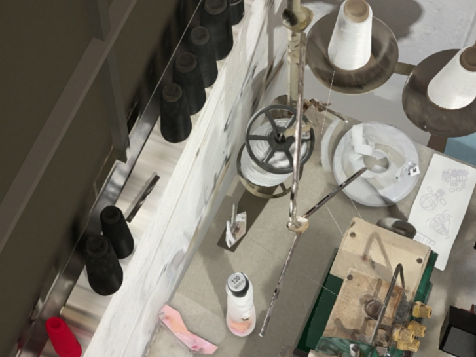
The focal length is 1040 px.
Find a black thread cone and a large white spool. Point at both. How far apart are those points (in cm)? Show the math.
Black thread cone: pixel (177, 112), depth ≈ 140.4 cm
Large white spool: pixel (264, 171), depth ≈ 174.3 cm
Difference in the image plane ≈ 14.2 cm
Depth difference = 174.3 - 140.4 = 33.9 cm
Distance = sqrt(difference in the image plane^2 + depth difference^2) = sqrt(14.2^2 + 33.9^2) = 36.8 cm
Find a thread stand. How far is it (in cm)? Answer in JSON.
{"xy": [420, 103], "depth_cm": 163.2}
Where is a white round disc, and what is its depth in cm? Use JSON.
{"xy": [371, 137], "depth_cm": 196.1}
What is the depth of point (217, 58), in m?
1.530
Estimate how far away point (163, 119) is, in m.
1.427
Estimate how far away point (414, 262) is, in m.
1.731
